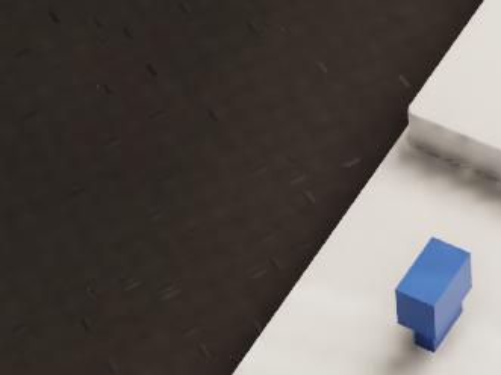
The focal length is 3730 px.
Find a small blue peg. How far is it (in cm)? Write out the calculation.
Location: (432, 292)
Endpoints: (410, 327), (462, 249)
Size in pixels = sqrt((462 - 410)^2 + (327 - 249)^2) = 94 px
Real size ≈ 2.6 cm
Distance from the camera = focal length * real size / size in pixels = 3730 * 2.6 / 94 = 103.2 cm
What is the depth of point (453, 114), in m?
1.070
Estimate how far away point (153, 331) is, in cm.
105.4
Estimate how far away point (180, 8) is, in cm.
112.1
